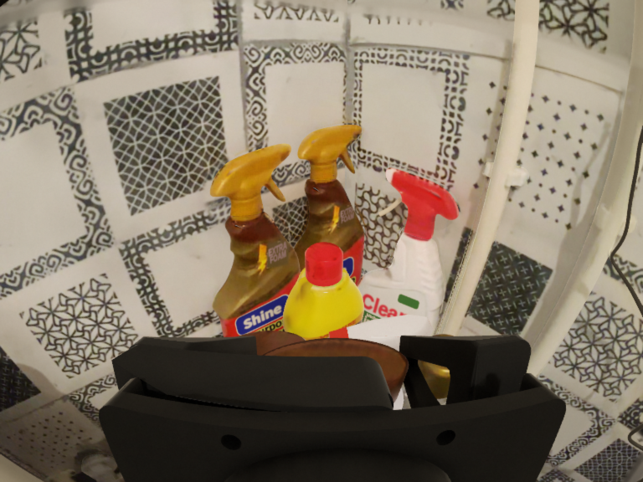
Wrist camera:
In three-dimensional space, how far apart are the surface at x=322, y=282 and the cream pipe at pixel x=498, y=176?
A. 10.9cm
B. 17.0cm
B
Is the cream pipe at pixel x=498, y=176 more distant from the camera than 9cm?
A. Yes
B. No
A
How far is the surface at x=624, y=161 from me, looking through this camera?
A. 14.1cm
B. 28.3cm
A
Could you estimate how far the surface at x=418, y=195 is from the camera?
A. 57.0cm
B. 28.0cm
B
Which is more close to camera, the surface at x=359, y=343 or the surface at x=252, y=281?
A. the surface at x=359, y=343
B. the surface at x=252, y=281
A
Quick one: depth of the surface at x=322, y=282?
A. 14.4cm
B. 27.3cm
B
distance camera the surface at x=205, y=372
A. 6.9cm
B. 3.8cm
A
